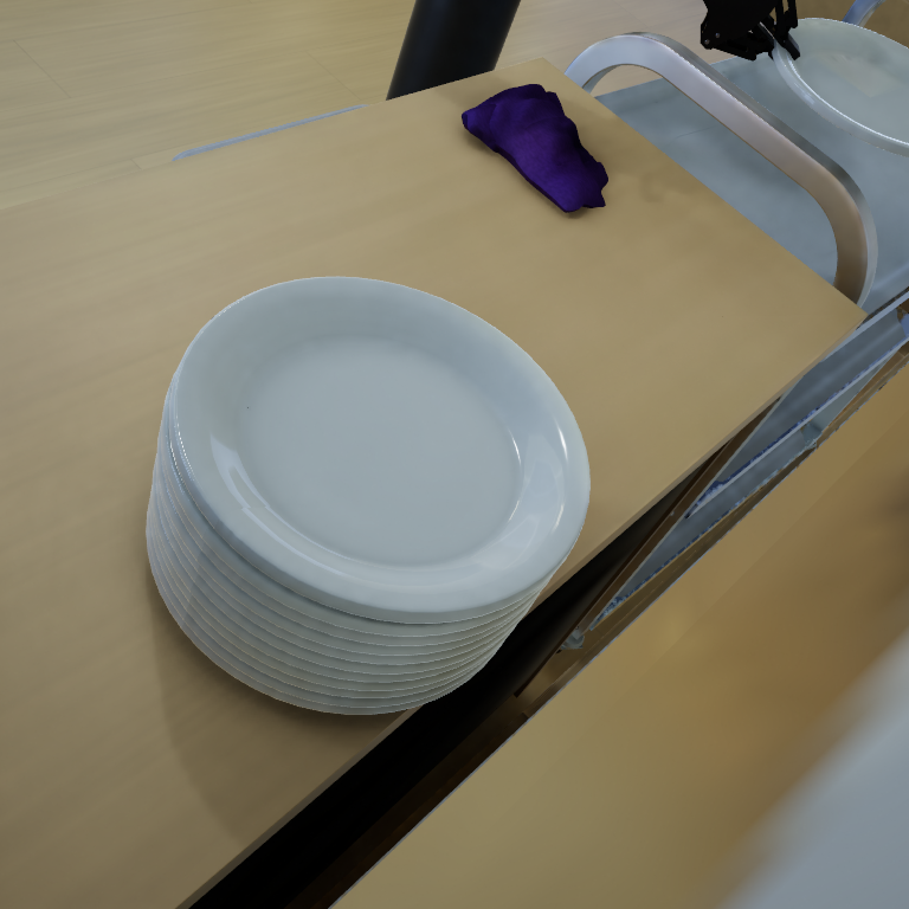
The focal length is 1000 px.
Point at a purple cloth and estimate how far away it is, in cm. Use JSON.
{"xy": [533, 149], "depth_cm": 83.1}
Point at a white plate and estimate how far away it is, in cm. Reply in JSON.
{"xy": [211, 568], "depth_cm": 42.0}
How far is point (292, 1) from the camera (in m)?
2.468
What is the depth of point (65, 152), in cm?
186.0
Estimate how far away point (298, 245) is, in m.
0.691
